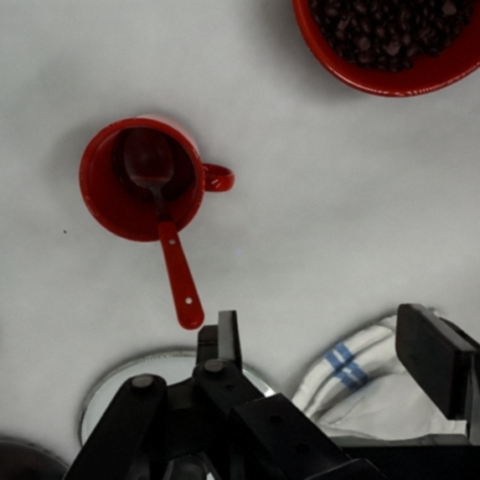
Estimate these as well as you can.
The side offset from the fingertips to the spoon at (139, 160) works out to 9.9 cm left.
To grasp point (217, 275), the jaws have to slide left.
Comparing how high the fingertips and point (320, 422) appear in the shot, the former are higher.
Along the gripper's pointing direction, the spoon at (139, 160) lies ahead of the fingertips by 22.6 cm.
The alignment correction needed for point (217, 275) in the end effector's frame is 3.1 cm left and 7.1 cm down.
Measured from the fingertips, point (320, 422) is 34.9 cm away.
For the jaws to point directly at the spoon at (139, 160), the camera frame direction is up.
